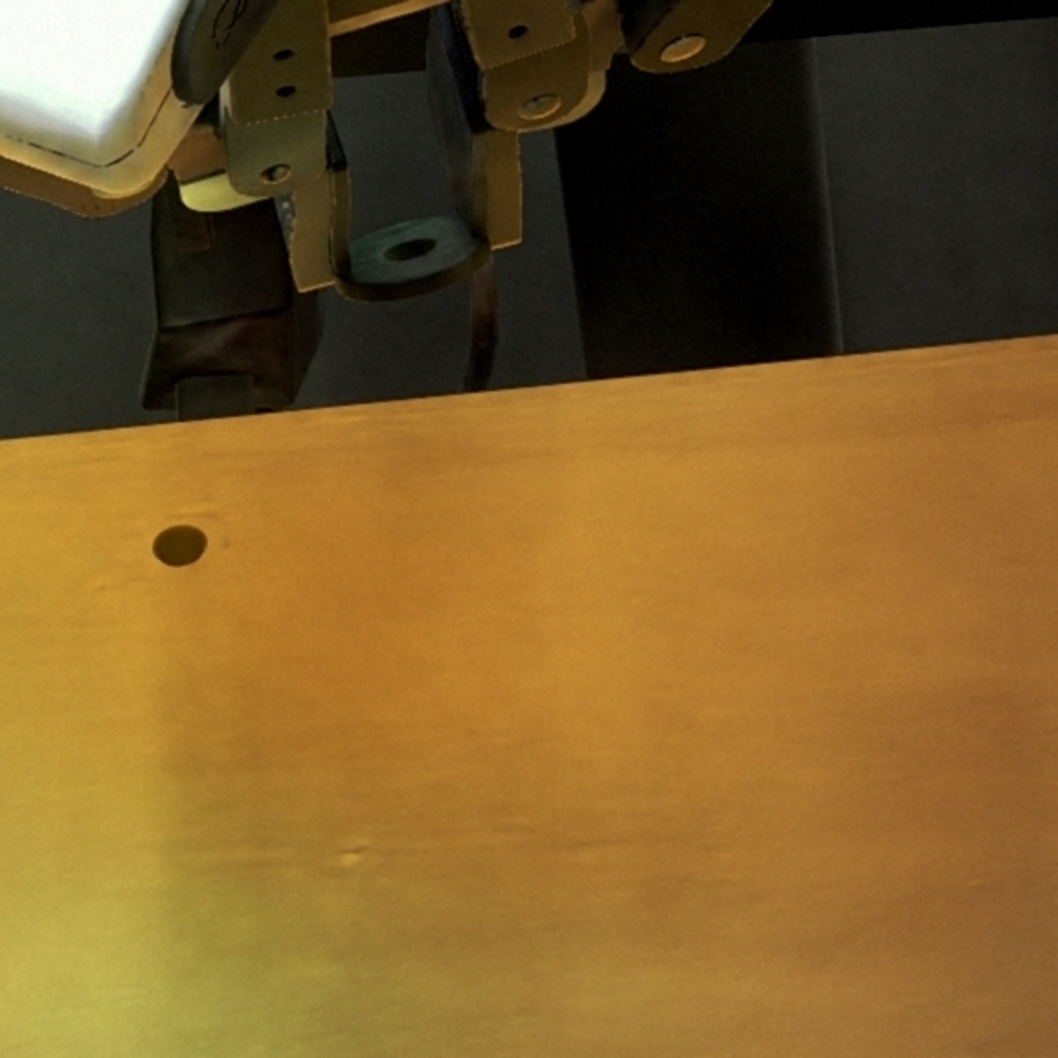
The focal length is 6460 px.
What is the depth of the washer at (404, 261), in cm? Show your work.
Real span ≈ 2.0 cm
Edges: (334, 279), (490, 240)
Span in pixels = √((490 − 334)² + (279 − 240)²) = 161 px
Distance = focal length × real span ÷ span in pixels = 6460 × 2.0 ÷ 161 = 80.2 cm
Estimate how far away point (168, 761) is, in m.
0.945
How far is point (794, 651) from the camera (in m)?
0.943
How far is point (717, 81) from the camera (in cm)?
167.2
